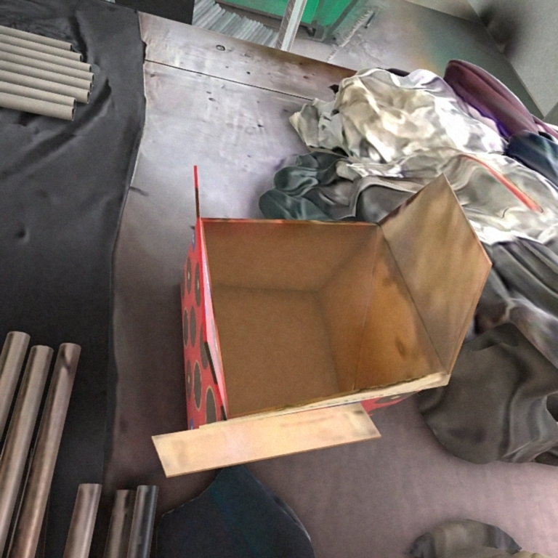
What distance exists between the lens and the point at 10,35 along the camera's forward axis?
427 mm

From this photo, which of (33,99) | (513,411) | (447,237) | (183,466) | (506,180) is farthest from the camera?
(506,180)

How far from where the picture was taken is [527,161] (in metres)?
0.436

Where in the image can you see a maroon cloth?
[507, 119]

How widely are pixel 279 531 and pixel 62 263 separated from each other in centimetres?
25.7

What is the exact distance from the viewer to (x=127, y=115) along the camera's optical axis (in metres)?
0.434

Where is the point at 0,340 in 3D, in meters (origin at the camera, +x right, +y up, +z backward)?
(-0.196, -0.043, -0.285)

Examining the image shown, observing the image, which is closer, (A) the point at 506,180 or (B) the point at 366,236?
(B) the point at 366,236

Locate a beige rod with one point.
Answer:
[11,51]

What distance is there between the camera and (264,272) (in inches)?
13.52

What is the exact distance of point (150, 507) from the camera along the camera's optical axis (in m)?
0.240

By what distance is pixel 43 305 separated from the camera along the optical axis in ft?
1.006

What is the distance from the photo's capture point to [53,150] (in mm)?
382

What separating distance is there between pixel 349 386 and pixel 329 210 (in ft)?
0.551

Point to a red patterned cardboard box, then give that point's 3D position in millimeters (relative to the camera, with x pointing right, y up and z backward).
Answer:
[340, 298], at (53, -17, -349)

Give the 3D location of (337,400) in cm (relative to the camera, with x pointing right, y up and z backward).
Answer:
(3.1, -6.4, -21.2)

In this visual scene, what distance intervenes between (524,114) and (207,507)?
1.782ft

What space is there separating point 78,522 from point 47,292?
167 mm

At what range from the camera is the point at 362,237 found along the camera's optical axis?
0.313 m

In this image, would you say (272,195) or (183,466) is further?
(272,195)
